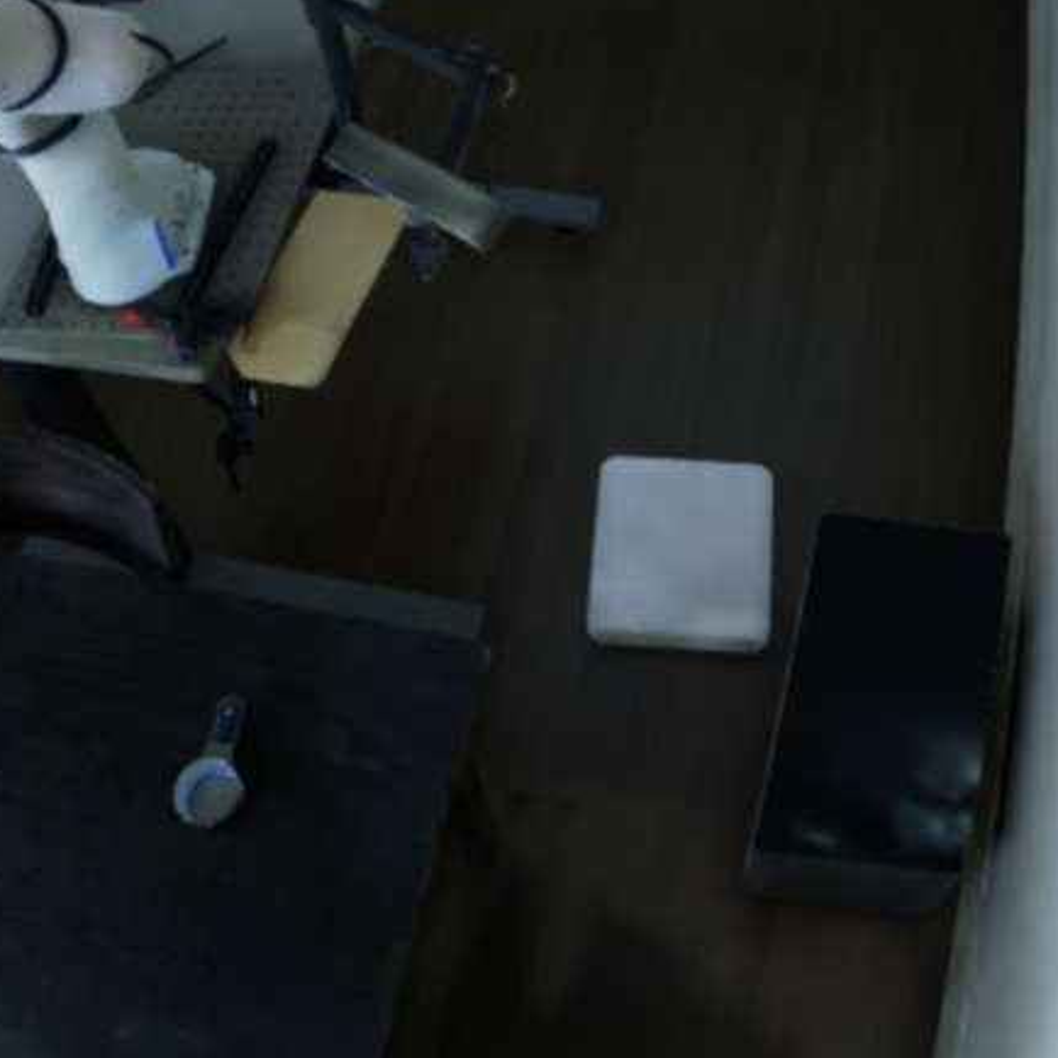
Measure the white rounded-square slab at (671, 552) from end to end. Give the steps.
True size ≈ 29.7 cm
Opposite edges: (592, 548), (769, 559)
Apparent size = √((769 − 592)² + (559 − 548)²) = 177 px
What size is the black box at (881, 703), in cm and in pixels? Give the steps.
True size ≈ 58.4 cm
Opposite edges: (848, 906), (912, 522)
Apparent size = √((912 − 848)² + (906 − 522)²) = 389 px
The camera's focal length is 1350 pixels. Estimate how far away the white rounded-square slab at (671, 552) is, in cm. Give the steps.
Distance from the camera = focal length × true size ÷ apparent size = 1350 × 29.7 ÷ 177 = 226.5 cm
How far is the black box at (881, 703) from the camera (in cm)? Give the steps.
Distance from the camera = focal length × true size ÷ apparent size = 1350 × 58.4 ÷ 389 = 202.7 cm
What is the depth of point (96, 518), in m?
1.505
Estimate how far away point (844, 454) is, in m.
2.337
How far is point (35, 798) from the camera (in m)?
1.403
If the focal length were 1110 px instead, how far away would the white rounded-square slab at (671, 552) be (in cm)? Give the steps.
Distance from the camera = focal length × true size ÷ apparent size = 1110 × 29.7 ÷ 177 = 186.3 cm
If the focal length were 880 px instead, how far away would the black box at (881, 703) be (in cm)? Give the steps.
Distance from the camera = focal length × true size ÷ apparent size = 880 × 58.4 ÷ 389 = 132.1 cm
